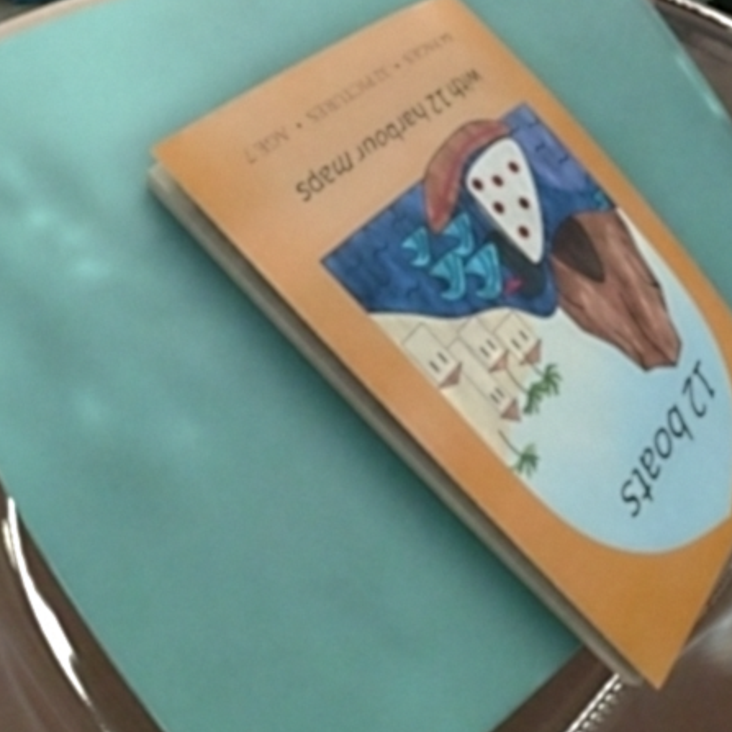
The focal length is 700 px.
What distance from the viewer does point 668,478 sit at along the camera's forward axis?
7.64 inches

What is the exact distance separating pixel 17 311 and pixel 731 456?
216 mm

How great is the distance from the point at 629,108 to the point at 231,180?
166mm

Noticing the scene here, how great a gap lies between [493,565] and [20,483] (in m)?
0.123

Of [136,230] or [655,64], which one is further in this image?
[655,64]

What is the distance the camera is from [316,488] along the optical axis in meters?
0.171

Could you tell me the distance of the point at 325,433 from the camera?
17.5cm

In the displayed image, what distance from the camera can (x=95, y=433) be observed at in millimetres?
156

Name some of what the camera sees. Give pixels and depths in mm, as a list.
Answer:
- orange book [488, 338]: 183 mm

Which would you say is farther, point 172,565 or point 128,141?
point 128,141

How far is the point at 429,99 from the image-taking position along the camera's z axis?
19.9 cm

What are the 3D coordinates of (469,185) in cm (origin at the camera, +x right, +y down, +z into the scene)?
(2.9, -5.2, 19.5)

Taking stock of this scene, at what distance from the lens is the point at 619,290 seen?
0.675ft

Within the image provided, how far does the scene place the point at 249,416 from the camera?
170 mm

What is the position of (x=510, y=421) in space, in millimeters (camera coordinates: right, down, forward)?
(37, 14, 178)

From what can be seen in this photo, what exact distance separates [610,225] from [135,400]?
153 millimetres

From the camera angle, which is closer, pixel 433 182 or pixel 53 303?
pixel 53 303

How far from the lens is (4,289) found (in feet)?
0.513
